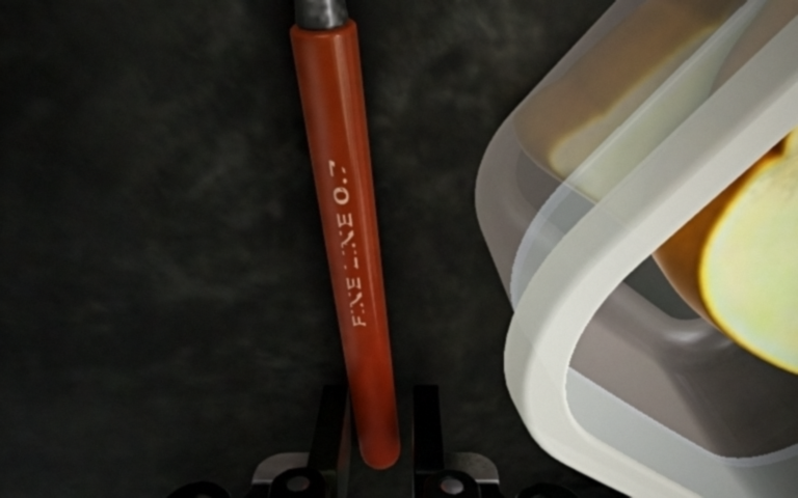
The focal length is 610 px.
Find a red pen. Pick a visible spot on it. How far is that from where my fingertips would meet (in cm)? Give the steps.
Where the fingertips would meet: pixel (380, 418), depth ≈ 17.3 cm
Red pen: pixel (366, 355), depth ≈ 14.9 cm
Forward = object depth - fingertip depth = 14.9 - 17.3 = -2.4 cm
Right of the fingertips ≈ -0.3 cm
Down from the fingertips ≈ -2.2 cm
Distance = √(forward² + right² + down²) = √((-2.4)² + (-0.3)² + (-2.2)²) = 3.3 cm
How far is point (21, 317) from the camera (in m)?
0.138
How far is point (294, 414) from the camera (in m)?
0.174
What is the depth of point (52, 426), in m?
0.158
